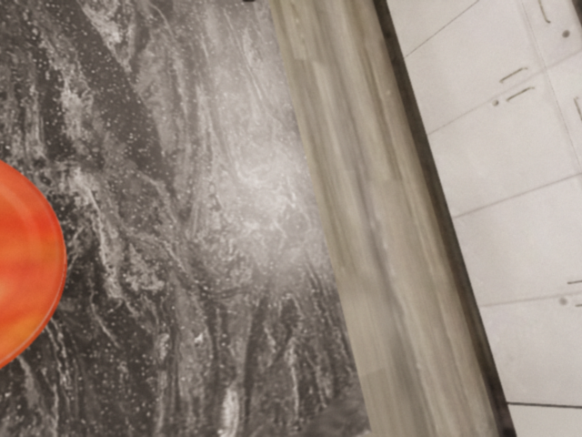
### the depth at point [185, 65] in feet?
1.3 feet

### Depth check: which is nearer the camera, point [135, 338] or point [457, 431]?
point [135, 338]

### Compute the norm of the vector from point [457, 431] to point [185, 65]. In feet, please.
6.1 feet

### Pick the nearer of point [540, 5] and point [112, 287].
point [112, 287]

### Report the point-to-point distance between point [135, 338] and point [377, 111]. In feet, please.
6.2 feet

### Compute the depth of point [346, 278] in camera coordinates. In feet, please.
5.5 feet

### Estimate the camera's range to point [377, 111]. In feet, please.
6.7 feet

